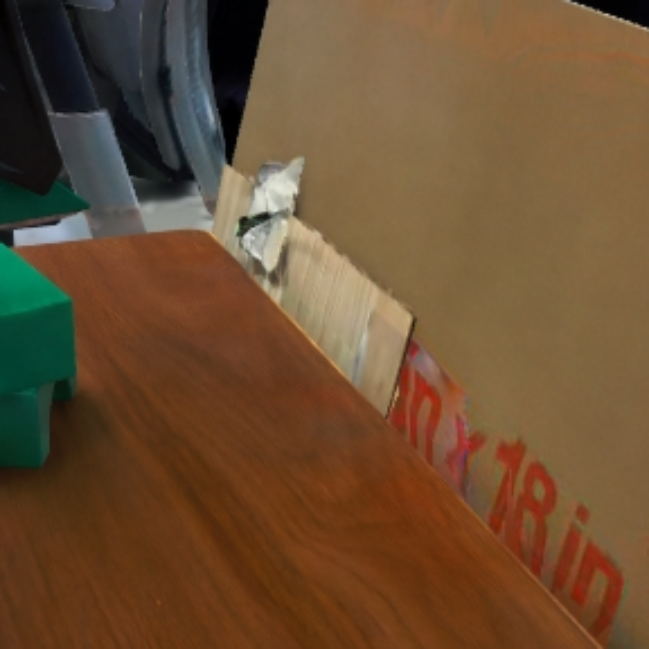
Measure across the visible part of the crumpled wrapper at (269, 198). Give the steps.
Actual span ≈ 4.9 cm
Endpoints: (253, 256), (280, 164)
Span in the image = sqrt((280 - 253)^2 + (256 - 164)^2) = 96 px
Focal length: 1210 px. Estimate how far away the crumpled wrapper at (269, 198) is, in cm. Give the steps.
Distance = focal length * actual span / span in the image = 1210 * 4.9 / 96 = 61.8 cm
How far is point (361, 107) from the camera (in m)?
0.542
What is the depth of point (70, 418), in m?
0.447
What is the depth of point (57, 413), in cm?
44.9
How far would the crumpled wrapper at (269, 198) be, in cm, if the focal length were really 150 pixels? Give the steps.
Distance = focal length * actual span / span in the image = 150 * 4.9 / 96 = 7.7 cm
